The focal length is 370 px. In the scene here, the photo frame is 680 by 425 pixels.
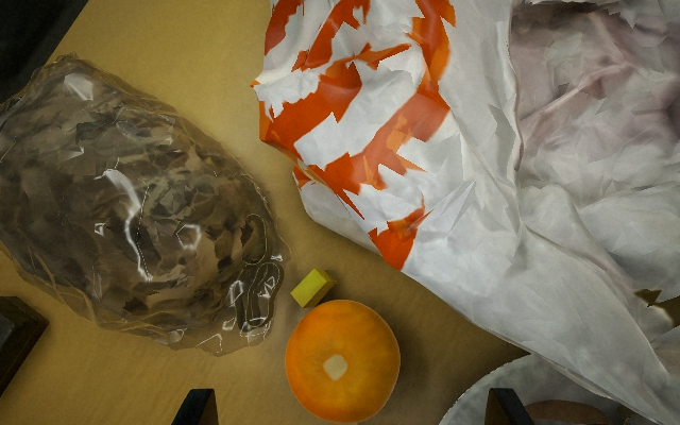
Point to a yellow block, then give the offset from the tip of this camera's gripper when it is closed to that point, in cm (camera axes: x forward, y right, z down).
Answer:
[323,285], offset (13.5, -1.5, -0.8)

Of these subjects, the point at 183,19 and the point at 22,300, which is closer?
the point at 22,300

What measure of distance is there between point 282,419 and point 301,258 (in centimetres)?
12.0

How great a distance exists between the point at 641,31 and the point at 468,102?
0.193 metres

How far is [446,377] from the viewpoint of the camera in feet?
0.867

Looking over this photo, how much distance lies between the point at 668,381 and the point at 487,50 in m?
0.191

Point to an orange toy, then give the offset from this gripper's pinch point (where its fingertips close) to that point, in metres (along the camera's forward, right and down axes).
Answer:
(344,383), offset (0.089, -0.001, 0.041)

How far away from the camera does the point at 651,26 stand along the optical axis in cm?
27.5

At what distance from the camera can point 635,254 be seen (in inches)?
8.70

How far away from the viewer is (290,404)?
0.278 meters

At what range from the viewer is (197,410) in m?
0.105

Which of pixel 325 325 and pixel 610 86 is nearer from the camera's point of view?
pixel 325 325

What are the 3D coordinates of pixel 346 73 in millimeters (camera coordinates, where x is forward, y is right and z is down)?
(201, 4, -75)

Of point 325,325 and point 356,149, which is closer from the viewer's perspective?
point 356,149

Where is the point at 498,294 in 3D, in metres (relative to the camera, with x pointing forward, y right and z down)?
(0.170, 0.073, 0.038)

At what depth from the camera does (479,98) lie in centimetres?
20.1

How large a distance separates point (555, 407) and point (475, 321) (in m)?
0.130

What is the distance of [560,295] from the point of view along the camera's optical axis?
17.0 centimetres

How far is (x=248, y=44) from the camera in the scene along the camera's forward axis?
0.359 metres
